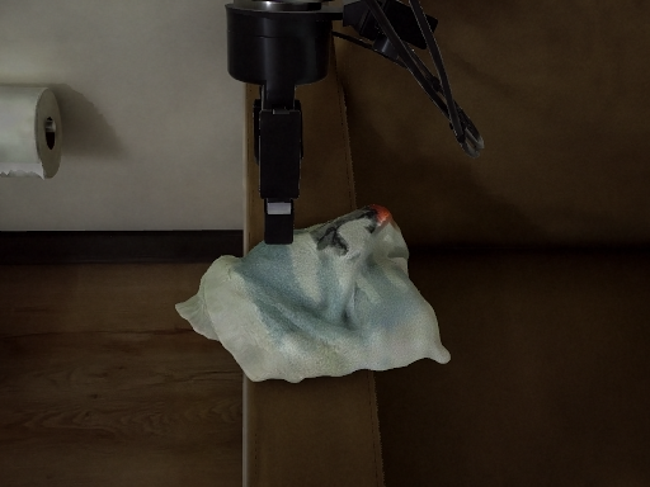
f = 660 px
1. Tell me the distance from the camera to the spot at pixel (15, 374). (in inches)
Measured from the camera, the spot at pixel (15, 374) is 47.7 in away.
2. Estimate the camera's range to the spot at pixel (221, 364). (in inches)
The spot at pixel (221, 364) sits 49.5 in from the camera.
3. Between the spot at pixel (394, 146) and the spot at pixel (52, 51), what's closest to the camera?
Comparing how far the spot at pixel (394, 146) and the spot at pixel (52, 51) are from the camera, the nearer is the spot at pixel (394, 146).
